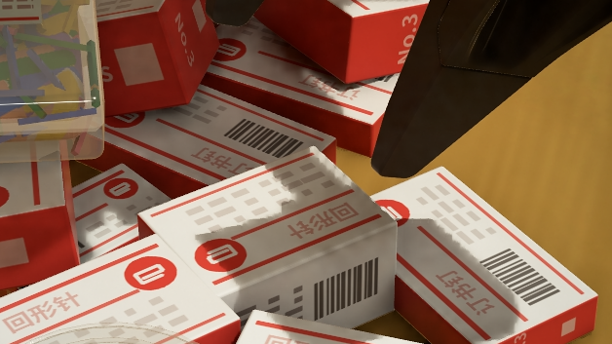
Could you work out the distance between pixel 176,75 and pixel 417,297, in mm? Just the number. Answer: 98
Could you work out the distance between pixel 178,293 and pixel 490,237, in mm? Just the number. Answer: 88
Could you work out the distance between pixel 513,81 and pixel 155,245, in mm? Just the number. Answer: 99
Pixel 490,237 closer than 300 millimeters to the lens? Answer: No.
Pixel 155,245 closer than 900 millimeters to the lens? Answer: Yes.
